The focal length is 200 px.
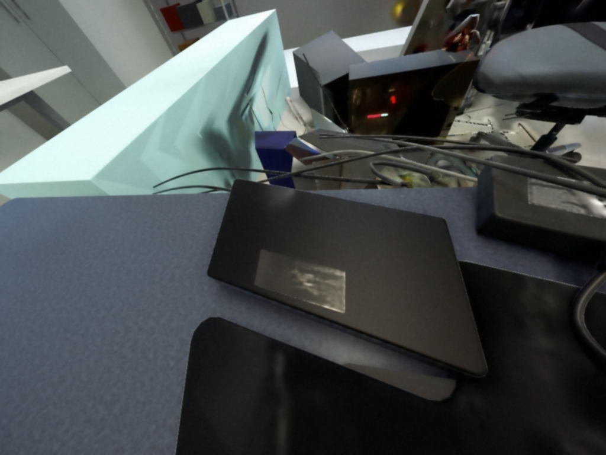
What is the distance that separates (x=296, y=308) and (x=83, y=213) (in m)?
0.352

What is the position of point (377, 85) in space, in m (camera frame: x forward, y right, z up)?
(1.035, 0.387, 0.738)

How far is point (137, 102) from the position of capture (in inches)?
32.44

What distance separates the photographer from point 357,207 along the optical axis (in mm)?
168

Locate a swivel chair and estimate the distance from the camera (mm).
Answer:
(518, 67), 635 mm

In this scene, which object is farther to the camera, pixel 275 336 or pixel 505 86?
pixel 505 86

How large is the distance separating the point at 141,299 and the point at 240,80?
1.395 m

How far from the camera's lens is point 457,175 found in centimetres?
23.7

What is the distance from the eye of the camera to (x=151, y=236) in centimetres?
23.0

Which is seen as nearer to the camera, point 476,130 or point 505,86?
point 505,86

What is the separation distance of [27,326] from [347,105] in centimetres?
172.0

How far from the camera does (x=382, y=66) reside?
105.7 cm

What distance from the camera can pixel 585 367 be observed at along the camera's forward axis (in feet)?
0.323

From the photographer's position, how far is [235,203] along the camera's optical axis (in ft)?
0.650

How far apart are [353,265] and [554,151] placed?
1404 millimetres

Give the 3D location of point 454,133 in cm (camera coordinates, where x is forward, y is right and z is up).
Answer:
(133.7, 102.1, 63.1)

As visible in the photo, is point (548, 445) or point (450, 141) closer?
point (548, 445)

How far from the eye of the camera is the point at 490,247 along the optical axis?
15.5cm
